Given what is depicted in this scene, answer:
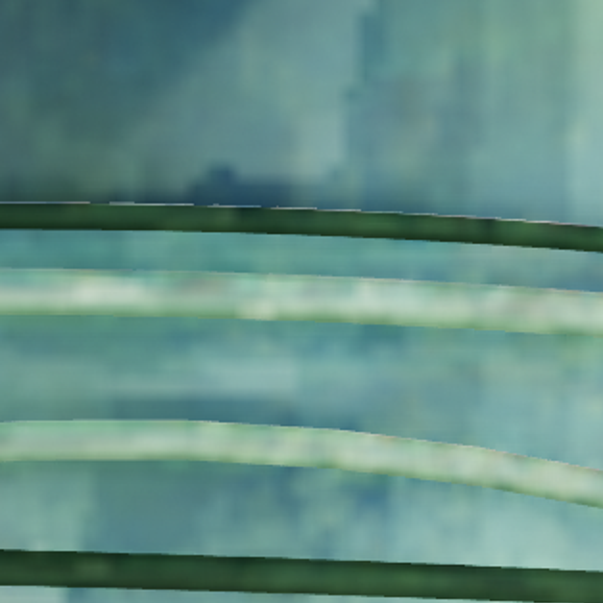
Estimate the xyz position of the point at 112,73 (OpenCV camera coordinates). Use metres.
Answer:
(-0.008, -0.009, 0.044)

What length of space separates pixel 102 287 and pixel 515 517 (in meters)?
0.02

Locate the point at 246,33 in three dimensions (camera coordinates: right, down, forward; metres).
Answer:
(-0.002, -0.011, 0.044)

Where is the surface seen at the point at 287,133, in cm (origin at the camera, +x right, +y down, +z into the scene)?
(-0.1, -0.7, 4.4)

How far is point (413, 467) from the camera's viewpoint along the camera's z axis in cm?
3.9

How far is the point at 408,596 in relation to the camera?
0.04m

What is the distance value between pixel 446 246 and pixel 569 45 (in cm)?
1.0

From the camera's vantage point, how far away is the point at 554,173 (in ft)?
0.15

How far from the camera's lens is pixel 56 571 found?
3.7 centimetres

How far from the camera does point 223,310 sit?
40 millimetres

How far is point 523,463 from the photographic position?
0.129 ft

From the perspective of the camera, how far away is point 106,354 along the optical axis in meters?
0.04

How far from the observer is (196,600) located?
0.04 meters

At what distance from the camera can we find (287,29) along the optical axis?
0.145ft

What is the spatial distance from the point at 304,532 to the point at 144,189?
0.047 feet
